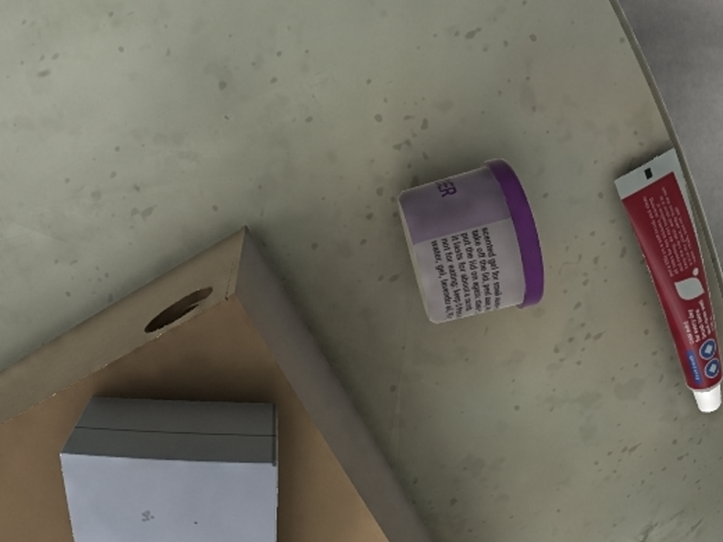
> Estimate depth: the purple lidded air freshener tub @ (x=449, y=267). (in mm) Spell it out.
two hundred thirty-seven millimetres
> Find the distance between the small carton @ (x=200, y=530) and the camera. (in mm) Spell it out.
one hundred sixty millimetres
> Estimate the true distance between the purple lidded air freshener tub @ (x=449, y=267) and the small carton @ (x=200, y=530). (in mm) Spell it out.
one hundred twenty-nine millimetres
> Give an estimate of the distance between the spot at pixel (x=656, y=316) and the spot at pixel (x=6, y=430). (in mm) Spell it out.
three hundred eight millimetres
